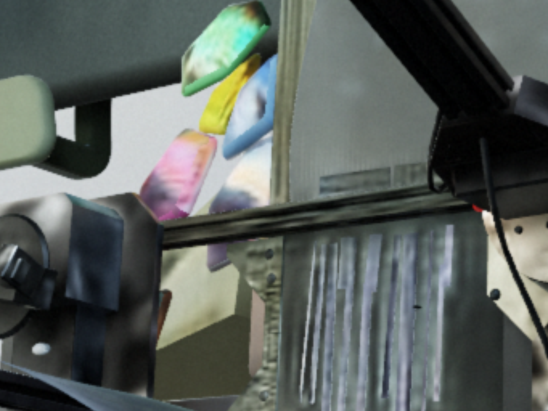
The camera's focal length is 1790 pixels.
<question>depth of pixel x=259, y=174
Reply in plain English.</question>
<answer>Looks like 1.50 metres.</answer>
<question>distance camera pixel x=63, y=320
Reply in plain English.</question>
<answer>It's 1.42 metres away.</answer>
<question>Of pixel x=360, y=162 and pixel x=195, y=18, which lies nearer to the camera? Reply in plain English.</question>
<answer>Pixel x=360, y=162, it seems.</answer>
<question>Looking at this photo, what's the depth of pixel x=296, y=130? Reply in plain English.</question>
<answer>Around 1.40 metres.</answer>
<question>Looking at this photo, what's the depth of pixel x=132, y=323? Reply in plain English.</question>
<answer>Estimated at 1.42 metres.</answer>
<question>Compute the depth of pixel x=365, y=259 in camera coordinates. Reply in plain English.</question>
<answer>1.33 metres or so.</answer>
